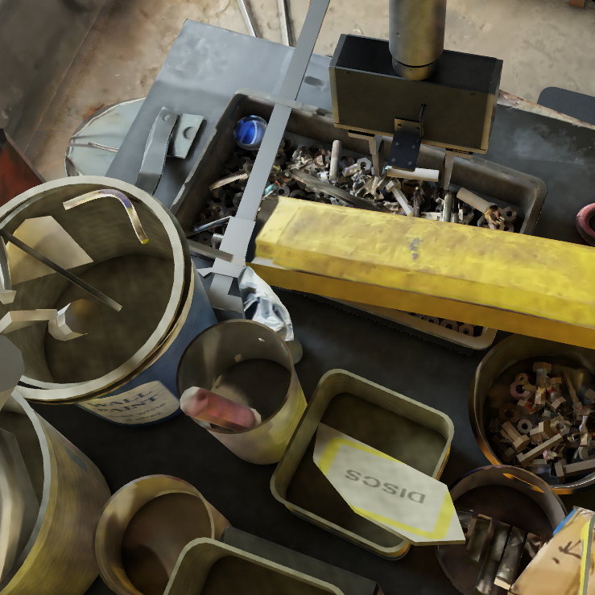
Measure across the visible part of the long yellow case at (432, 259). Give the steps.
Actual span ≈ 8.9 cm
Opposite edges: (422, 313), (441, 220)
Span in the image = √((441 - 422)² + (313 - 220)²) = 95 px
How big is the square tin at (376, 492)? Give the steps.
Actual span ≈ 13.6 cm
Opposite edges: (352, 542), (420, 402)
Span in the image = √((420 - 352)² + (542 - 402)²) = 156 px
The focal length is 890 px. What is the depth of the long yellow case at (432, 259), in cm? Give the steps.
Depth = focal length × actual span / span in the image = 890 × 8.9 / 95 = 83.4 cm
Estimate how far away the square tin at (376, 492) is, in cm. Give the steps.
Depth = focal length × actual span / span in the image = 890 × 13.6 / 156 = 77.6 cm
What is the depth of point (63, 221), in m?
0.833
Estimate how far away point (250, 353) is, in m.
0.844
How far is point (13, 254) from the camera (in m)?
0.800
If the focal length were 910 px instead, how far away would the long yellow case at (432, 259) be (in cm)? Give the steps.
Depth = focal length × actual span / span in the image = 910 × 8.9 / 95 = 85.3 cm
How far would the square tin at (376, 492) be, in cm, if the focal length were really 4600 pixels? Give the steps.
Depth = focal length × actual span / span in the image = 4600 × 13.6 / 156 = 401.0 cm
